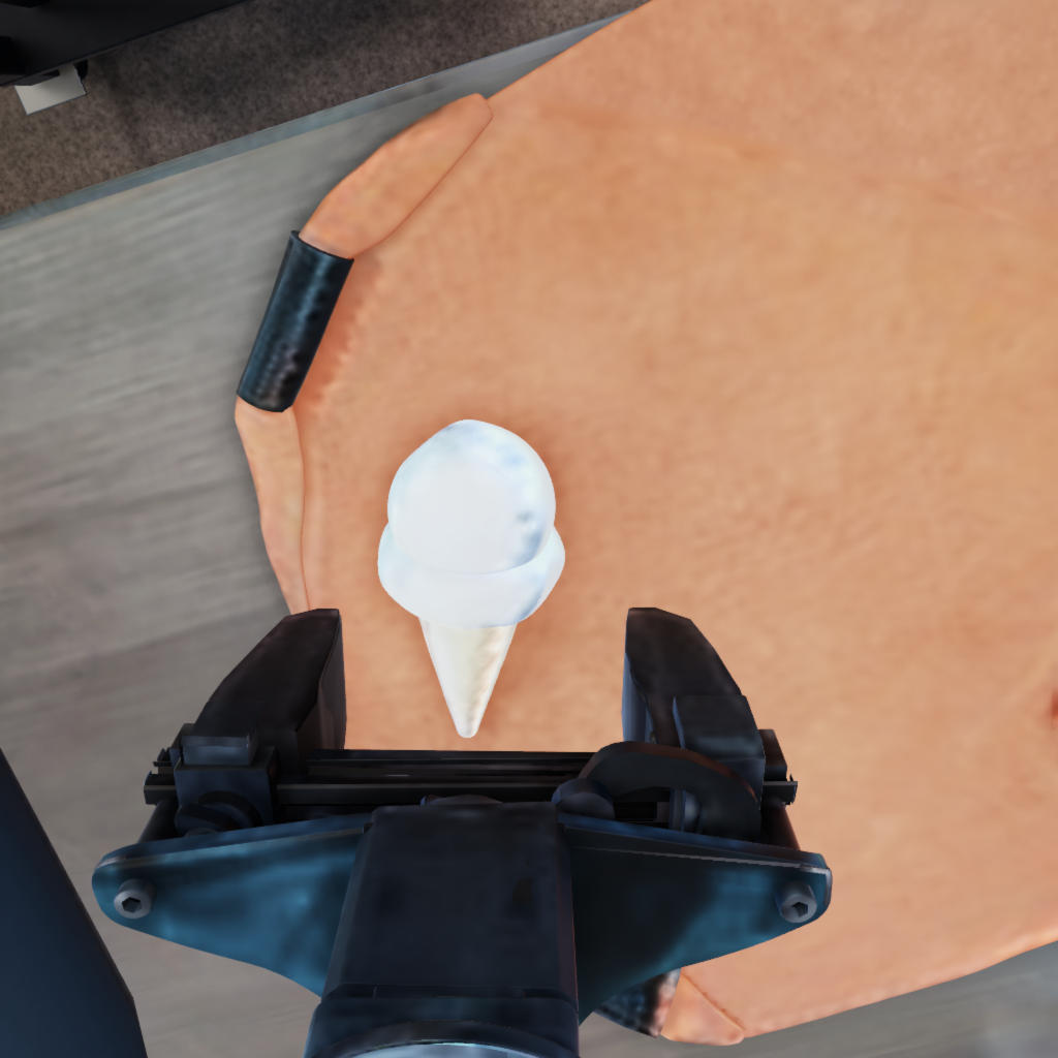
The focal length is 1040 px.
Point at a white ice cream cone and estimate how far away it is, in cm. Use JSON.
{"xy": [477, 525], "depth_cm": 21.8}
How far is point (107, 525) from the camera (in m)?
0.266
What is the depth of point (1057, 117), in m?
0.225
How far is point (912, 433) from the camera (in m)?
0.253
